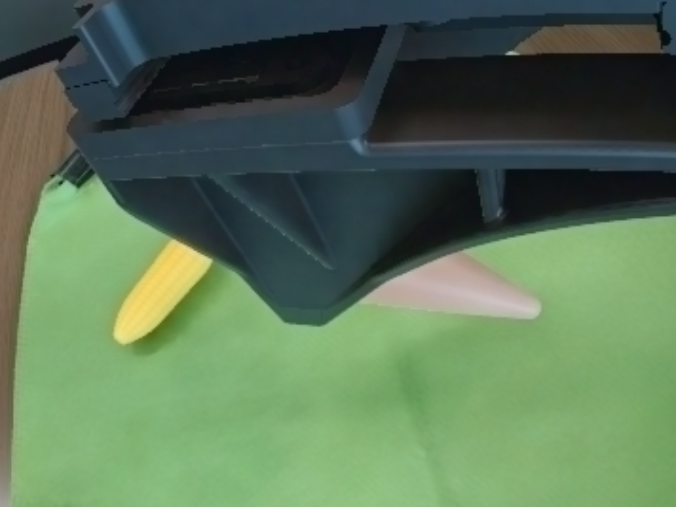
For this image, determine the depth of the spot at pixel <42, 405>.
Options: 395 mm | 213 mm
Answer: 213 mm
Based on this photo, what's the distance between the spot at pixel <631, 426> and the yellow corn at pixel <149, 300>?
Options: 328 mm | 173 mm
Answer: 173 mm
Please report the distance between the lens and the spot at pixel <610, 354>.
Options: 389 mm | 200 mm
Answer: 200 mm
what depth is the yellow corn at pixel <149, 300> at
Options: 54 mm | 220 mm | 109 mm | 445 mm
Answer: 220 mm
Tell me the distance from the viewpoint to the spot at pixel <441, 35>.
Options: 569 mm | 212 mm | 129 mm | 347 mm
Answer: 129 mm
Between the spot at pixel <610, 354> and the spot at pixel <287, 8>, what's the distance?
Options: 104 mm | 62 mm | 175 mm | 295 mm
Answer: 175 mm
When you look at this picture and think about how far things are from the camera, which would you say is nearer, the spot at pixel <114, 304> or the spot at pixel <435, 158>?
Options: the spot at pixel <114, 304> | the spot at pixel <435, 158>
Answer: the spot at pixel <435, 158>
